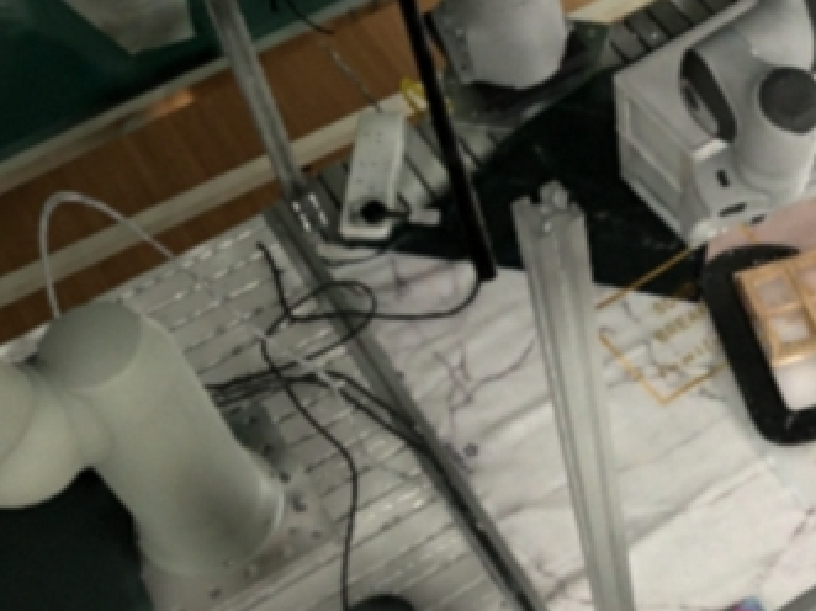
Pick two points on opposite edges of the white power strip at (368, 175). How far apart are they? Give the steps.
Real size ≈ 6.9 cm
Edge pixels: (350, 172), (398, 180)
Apparent size = √((398 − 350)² + (180 − 172)²) = 49 px
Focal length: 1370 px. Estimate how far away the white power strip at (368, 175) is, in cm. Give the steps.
Distance from the camera = focal length × real size ÷ apparent size = 1370 × 6.9 ÷ 49 = 192.9 cm
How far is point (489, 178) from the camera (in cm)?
191.7
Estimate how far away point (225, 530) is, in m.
1.50
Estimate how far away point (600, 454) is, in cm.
100.1
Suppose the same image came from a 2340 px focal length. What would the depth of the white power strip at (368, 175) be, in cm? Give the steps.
Distance from the camera = focal length × real size ÷ apparent size = 2340 × 6.9 ÷ 49 = 329.5 cm
